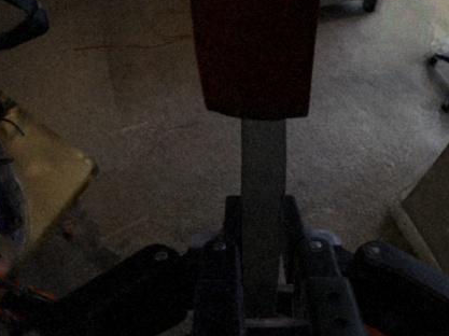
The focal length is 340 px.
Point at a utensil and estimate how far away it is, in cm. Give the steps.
Position in the image: (242, 68)
Endpoints: (202, 93), (308, 104)
Size in pixels = √((308 − 202)² + (104 − 93)²) = 107 px
Physical size ≈ 3.4 cm
Distance from the camera = focal length × physical size ÷ size in pixels = 340 × 3.4 ÷ 107 = 10.8 cm
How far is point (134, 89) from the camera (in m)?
1.66
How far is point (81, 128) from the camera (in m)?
1.52
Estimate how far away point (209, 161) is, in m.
1.41
